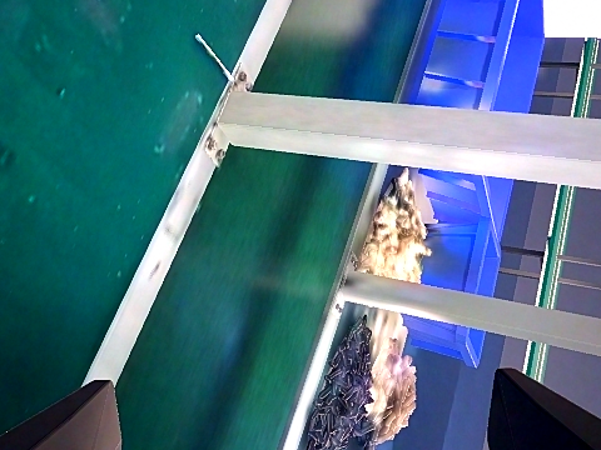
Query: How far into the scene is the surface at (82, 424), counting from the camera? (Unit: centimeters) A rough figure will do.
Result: 9 cm
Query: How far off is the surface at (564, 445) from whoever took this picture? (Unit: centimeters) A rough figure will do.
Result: 7 cm
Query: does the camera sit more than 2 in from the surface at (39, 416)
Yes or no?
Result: yes
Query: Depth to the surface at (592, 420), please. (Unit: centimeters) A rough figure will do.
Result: 7 cm
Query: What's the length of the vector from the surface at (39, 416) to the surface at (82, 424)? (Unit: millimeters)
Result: 6 mm
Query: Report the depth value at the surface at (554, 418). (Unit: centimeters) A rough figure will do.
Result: 8 cm
